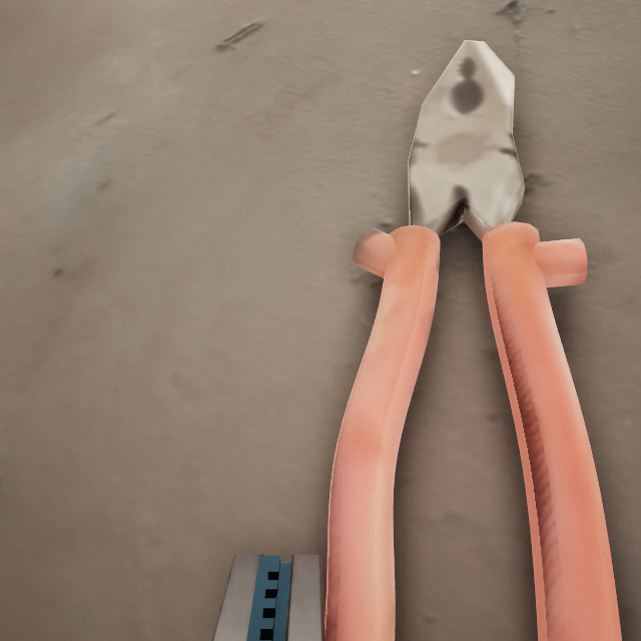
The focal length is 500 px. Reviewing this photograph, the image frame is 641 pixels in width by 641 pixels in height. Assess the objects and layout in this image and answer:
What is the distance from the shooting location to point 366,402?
0.379 feet

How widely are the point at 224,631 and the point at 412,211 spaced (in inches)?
4.37

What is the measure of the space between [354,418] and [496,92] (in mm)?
113

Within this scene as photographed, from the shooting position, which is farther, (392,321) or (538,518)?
(392,321)

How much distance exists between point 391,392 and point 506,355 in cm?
2.9

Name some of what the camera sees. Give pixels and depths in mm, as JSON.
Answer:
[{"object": "pink handled pliers", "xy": [468, 166], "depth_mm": 145}]

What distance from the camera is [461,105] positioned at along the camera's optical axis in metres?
0.157

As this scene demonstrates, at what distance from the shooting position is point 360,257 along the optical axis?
0.139 m

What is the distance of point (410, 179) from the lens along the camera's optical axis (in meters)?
0.148

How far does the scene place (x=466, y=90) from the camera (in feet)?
0.521

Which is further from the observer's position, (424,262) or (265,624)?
(424,262)

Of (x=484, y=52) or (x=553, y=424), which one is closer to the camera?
(x=553, y=424)

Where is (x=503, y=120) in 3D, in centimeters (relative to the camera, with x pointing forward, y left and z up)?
(15.0, -5.5, 6.1)

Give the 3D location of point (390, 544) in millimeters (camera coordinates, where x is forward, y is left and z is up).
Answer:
(106, -15, -48)

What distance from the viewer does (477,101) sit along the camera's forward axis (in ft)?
0.511

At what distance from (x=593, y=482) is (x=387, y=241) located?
7.4cm

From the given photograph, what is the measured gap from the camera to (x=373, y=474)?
4.28 inches

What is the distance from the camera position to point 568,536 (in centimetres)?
9.5
